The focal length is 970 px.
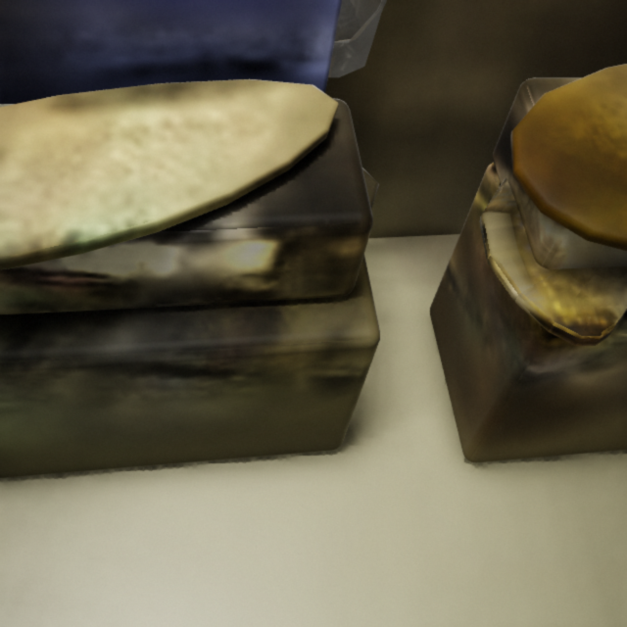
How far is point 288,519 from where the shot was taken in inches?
11.59

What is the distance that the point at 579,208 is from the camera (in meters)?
0.215

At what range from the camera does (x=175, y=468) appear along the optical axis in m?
0.298

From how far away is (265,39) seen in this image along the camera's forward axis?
231mm

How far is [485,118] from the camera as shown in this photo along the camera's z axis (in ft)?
1.004

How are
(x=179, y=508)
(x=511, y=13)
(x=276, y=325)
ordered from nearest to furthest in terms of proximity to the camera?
(x=276, y=325) < (x=511, y=13) < (x=179, y=508)

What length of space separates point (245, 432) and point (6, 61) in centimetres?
12.2

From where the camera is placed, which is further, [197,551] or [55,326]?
[197,551]

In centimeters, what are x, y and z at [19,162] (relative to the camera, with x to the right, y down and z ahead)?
(-6.3, -3.3, 20.8)

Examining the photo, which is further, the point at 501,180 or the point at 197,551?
the point at 197,551

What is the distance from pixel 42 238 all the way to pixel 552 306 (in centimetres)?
12.1

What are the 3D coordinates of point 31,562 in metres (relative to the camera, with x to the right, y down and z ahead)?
(-0.081, 0.072, 0.278)

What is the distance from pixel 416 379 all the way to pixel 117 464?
10.3 centimetres

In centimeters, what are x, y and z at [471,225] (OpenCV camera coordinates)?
(4.7, -2.6, 28.8)

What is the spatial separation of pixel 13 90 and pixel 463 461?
176 mm

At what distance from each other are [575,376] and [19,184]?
0.499 ft

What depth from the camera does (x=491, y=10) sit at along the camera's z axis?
268 millimetres

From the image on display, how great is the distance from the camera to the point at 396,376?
325mm

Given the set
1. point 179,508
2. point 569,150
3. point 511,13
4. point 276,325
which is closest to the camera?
point 569,150

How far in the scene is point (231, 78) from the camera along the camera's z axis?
240 millimetres

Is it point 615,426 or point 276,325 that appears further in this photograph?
point 615,426

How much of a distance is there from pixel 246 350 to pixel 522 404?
0.275 feet

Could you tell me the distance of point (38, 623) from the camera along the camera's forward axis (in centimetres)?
27.0
